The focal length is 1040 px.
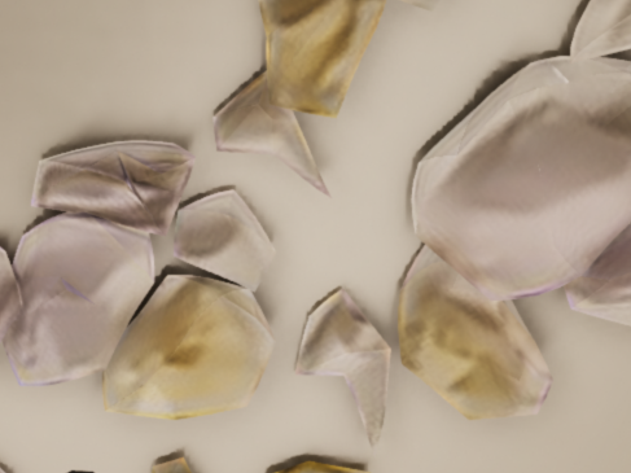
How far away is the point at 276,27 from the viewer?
0.195 meters

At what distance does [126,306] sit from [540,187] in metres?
0.088

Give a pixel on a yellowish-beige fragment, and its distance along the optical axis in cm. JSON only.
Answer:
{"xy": [223, 359], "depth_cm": 22.3}

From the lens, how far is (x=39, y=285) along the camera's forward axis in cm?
21.7

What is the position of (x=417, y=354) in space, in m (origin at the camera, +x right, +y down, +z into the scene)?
(0.022, 0.026, 0.228)

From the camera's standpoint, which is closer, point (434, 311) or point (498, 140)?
point (498, 140)

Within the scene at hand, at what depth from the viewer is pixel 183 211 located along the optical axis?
0.703ft

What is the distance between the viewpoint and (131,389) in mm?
223

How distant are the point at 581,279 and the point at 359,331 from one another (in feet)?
0.154

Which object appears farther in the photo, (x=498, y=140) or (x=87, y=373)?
(x=87, y=373)

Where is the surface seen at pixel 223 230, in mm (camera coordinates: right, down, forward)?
(-19, -1, 214)

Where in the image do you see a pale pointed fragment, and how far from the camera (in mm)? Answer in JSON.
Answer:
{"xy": [268, 132], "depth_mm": 204}

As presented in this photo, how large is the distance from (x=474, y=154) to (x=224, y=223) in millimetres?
52

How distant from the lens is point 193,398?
227 millimetres

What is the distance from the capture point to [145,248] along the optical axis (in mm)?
213

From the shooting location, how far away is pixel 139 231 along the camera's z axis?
0.212m

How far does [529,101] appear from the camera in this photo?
0.655 ft

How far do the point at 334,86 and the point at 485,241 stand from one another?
4.4cm
